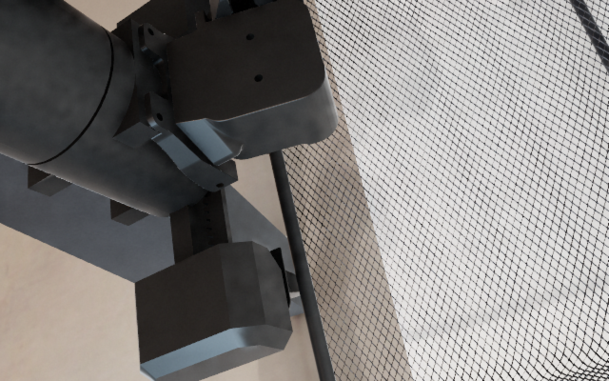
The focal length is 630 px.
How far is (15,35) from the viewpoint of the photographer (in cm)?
18.3

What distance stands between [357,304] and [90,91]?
1013 millimetres

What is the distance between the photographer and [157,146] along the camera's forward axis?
0.233m

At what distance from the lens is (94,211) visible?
0.675 m

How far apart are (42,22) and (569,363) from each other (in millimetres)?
309

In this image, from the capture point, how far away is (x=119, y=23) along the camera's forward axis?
319 millimetres

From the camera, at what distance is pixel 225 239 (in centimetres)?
25.3

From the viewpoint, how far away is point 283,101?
220mm

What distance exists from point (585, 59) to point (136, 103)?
0.312 m

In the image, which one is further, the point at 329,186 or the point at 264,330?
the point at 329,186

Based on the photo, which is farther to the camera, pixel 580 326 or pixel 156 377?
pixel 580 326

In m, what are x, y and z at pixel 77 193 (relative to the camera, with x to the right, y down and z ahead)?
(-0.229, 0.003, 0.634)

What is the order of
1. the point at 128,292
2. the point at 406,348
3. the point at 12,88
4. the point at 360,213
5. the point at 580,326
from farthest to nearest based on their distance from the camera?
the point at 128,292 > the point at 360,213 > the point at 406,348 > the point at 580,326 > the point at 12,88

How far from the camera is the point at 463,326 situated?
0.369 meters

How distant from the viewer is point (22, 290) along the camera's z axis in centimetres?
142.3

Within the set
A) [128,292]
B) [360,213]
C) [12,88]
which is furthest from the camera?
[128,292]

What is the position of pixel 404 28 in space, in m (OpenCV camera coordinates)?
(0.074, -0.119, 0.461)

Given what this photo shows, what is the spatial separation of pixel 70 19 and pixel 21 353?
1.339m

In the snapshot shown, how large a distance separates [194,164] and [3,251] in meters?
1.425

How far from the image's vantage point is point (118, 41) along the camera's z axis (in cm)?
22.5

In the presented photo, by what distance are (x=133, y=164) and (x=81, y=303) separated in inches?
48.57

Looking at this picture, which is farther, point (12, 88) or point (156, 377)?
point (156, 377)

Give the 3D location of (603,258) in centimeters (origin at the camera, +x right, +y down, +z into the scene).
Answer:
(17.1, 3.9, 35.9)
